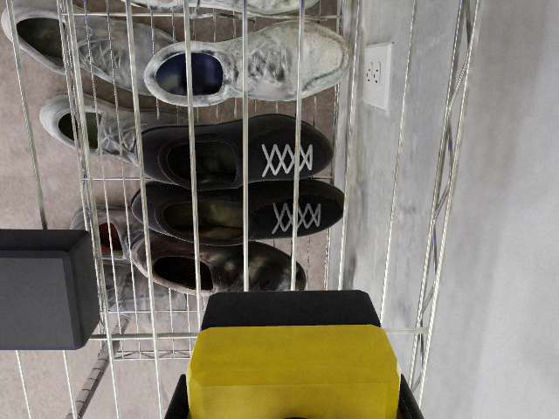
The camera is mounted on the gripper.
Is the spot at pixel 150,84 farther from the camera than the wire rack at pixel 113,337, or is it the other way around? the spot at pixel 150,84
Which of the spot at pixel 155,197 and the spot at pixel 441,359 is the camera farther from? the spot at pixel 155,197
In terms of depth, which comes first from the camera: the spot at pixel 130,398 or the spot at pixel 397,344? the spot at pixel 397,344
Tell me the distance from the viewpoint to the spot at pixel 460,250. approximately 344 mm
